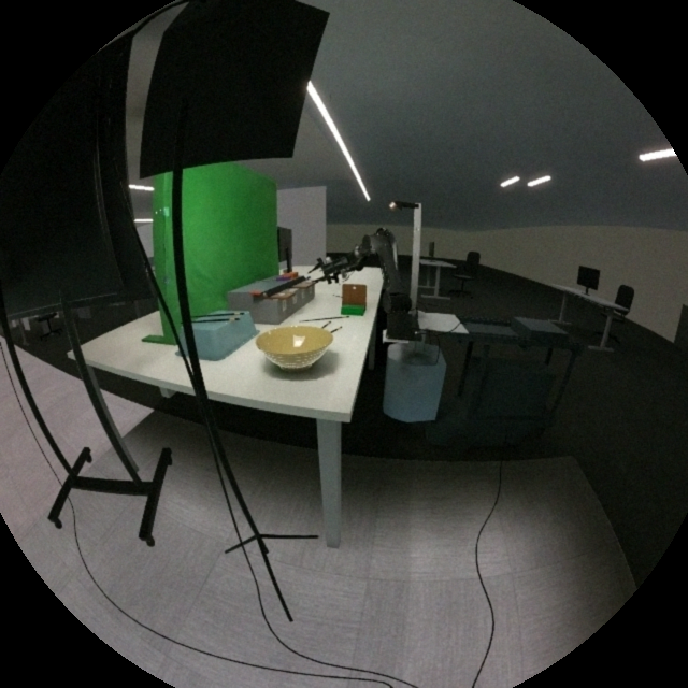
Q: Depth of the yellow bowl @ column 302, row 347 from the viewer? Reply in plain English.
A: About 0.81 meters from the camera.
Q: Do you think the spot at pixel column 157, row 143 or the spot at pixel column 162, row 462 is closer to the camera? Reply in plain English.
A: the spot at pixel column 157, row 143
Q: The spot at pixel column 364, row 297 from the yellow bowl @ column 302, row 347, distance? Reply in plain English.
A: Looks like 0.56 meters.
Q: Give me the range from the camera to the spot at pixel column 457, row 369. Reply in plain English.
A: Roughly 2.36 meters.
Q: What's the camera depth reading for the spot at pixel column 364, row 297? Reply in plain English.
A: The camera is 1.27 meters from the spot at pixel column 364, row 297.
